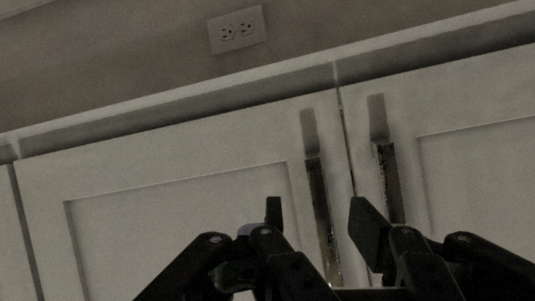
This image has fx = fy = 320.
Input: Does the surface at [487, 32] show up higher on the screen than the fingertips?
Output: Yes.
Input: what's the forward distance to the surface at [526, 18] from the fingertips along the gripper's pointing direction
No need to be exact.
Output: 15 cm.
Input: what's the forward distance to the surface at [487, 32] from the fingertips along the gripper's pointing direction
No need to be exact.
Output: 15 cm.
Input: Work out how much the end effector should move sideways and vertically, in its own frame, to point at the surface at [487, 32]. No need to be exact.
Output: 18 cm right / 10 cm up.
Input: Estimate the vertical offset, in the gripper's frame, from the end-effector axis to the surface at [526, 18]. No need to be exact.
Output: 11 cm up.
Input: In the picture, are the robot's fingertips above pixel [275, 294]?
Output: Yes.
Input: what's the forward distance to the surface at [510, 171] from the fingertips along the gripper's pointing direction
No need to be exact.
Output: 11 cm.
